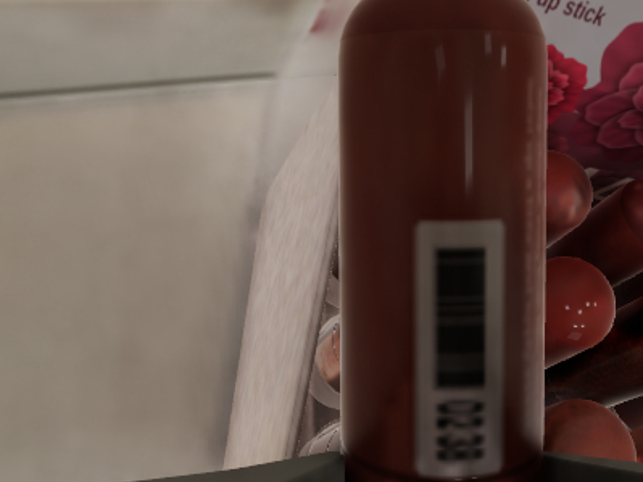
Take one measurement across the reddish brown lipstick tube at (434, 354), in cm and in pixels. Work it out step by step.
Real size ≈ 2.1 cm
Edges: (340, 354), (544, 354)
Size in the image = 544 − 340 = 204 px
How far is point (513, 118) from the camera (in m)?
0.067
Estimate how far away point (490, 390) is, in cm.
6.7
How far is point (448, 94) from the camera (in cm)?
6.5
